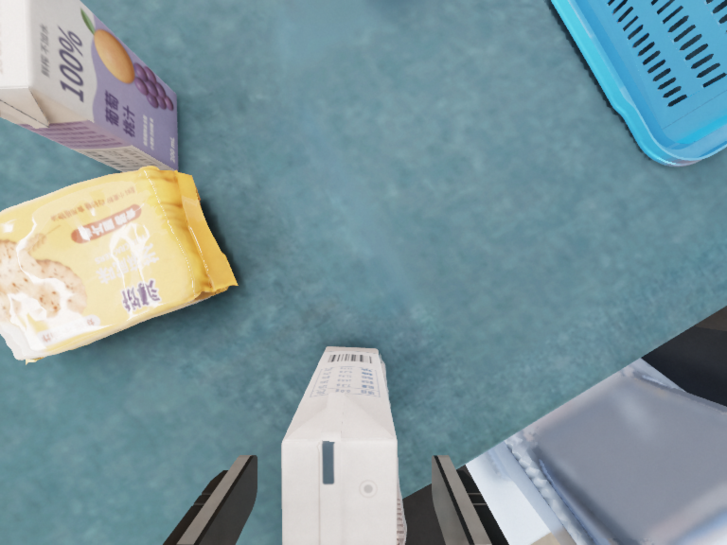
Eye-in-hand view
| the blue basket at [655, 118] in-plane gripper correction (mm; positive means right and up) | 242, 216 |
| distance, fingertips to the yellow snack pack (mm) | 191 |
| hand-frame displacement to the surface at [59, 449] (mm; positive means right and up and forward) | -233, -48, 78 |
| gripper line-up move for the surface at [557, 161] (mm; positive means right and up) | 168, 184 |
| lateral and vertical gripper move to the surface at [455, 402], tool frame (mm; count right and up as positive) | 83, -12 |
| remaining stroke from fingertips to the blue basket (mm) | 73 |
